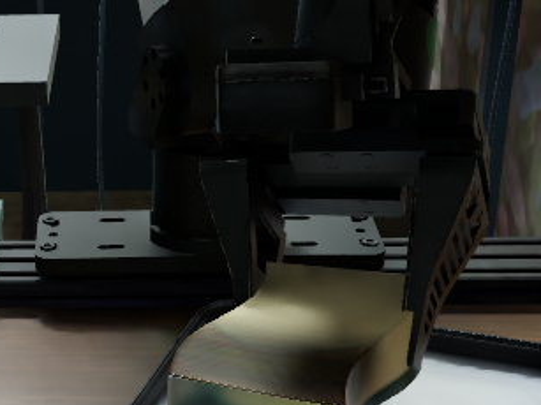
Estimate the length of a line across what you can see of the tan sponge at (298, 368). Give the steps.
Physical size ≈ 9.0 cm
Endpoints: (177, 348), (407, 386)
Size in the image = √((407 − 177)² + (386 − 348)²) = 233 px
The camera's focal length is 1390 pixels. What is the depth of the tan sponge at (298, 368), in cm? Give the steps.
Depth = focal length × physical size / size in the image = 1390 × 9.0 / 233 = 53.7 cm
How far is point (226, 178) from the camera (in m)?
0.542
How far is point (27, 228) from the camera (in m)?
1.584
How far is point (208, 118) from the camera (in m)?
0.731
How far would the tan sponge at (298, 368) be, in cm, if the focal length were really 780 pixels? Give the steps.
Depth = focal length × physical size / size in the image = 780 × 9.0 / 233 = 30.1 cm
